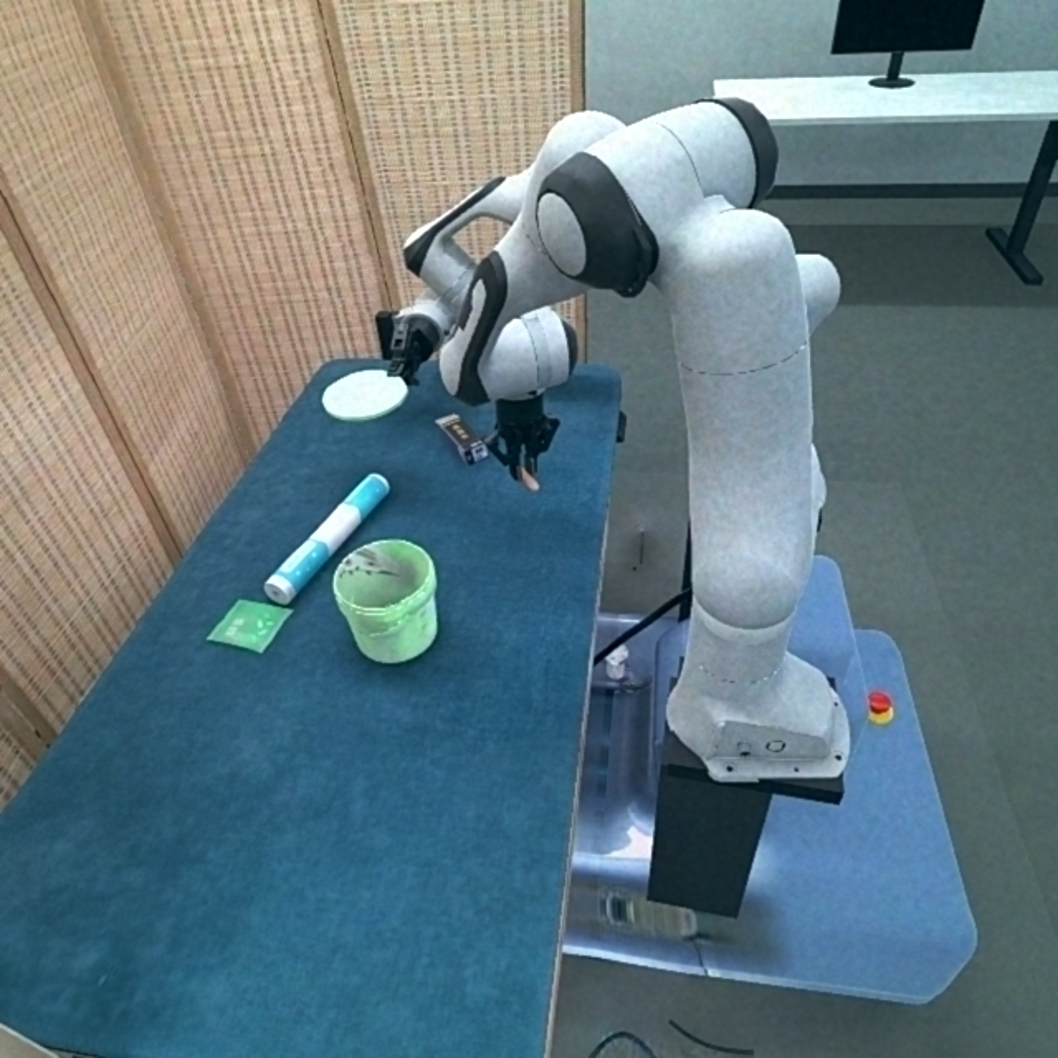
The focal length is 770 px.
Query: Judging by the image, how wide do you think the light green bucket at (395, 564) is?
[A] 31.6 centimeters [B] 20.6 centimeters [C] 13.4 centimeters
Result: [C] 13.4 centimeters
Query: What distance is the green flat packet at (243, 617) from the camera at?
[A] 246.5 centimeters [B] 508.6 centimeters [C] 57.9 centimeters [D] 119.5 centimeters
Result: [D] 119.5 centimeters
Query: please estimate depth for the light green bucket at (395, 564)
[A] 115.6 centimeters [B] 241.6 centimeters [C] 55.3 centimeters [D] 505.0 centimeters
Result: [A] 115.6 centimeters
